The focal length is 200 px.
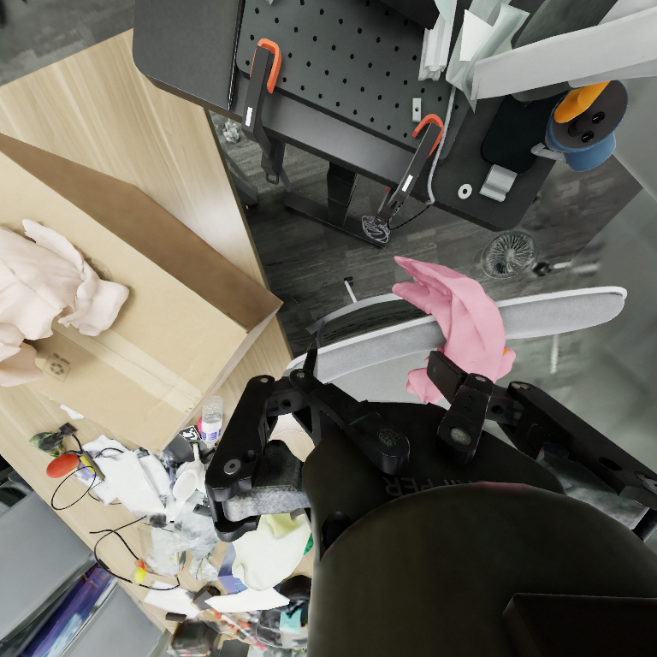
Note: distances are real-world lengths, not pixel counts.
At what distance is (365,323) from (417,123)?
507 mm

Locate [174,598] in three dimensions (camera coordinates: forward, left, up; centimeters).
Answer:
(106.1, 79.6, -140.0)

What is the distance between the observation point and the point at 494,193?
1.002 feet

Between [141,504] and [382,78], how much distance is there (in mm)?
1323

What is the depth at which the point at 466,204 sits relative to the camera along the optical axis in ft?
1.04

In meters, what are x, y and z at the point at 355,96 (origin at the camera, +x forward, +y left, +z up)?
(0.272, -0.036, 0.309)

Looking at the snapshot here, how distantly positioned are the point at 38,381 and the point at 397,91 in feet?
2.46

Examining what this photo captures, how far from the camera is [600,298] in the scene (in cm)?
23.5

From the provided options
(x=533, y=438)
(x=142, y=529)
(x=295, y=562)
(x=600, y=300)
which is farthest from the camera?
(x=142, y=529)

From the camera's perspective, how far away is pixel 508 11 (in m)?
0.18

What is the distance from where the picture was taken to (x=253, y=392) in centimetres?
9.7

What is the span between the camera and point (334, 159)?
309 millimetres

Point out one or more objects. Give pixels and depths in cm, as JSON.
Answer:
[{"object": "red ball", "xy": [57, 470], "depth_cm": 71.9}]

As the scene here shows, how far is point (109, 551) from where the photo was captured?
3.159ft

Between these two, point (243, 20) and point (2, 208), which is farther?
point (2, 208)

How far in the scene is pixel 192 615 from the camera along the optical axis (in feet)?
3.63

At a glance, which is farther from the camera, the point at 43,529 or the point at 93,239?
the point at 43,529

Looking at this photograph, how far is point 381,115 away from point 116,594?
2.14m
